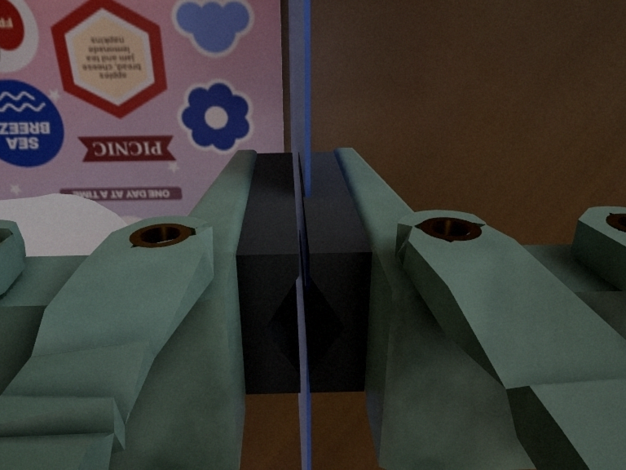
The camera's distance to point column 146, row 14 is greater than its distance to point column 108, row 248 by 15.2 cm.
From the lens, point column 42, row 129 is about 21.3 cm away.
Point column 209, row 53 is at a depth of 20.3 cm.
Point column 78, row 146 sits 21.7 cm from the camera.
Looking through the camera, point column 67, row 166 is about 22.0 cm away.
The distance from the camera to point column 59, row 167 is 22.1 cm.
